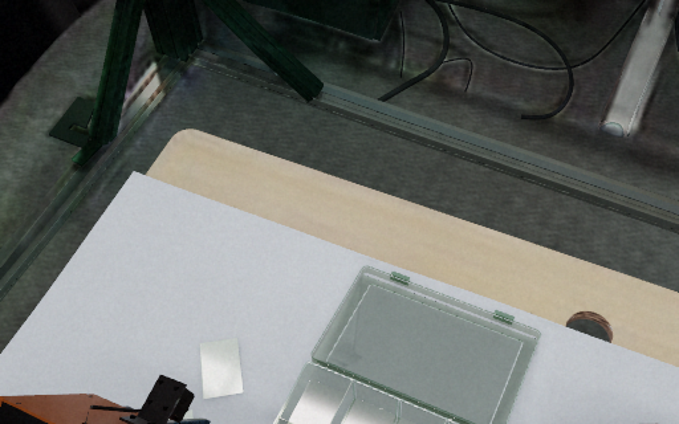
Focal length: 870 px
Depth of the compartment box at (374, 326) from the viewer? Around 89.4 centimeters
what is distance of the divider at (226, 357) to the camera Around 89.4 centimeters
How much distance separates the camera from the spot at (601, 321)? Around 93.8 centimeters
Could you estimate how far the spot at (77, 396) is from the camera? Around 66.2 centimeters
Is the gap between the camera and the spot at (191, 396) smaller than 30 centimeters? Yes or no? No
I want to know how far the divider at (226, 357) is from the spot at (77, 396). Around 24.7 centimeters
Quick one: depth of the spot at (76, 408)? Around 62.7 centimeters
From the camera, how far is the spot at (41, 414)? Around 59.2 centimeters
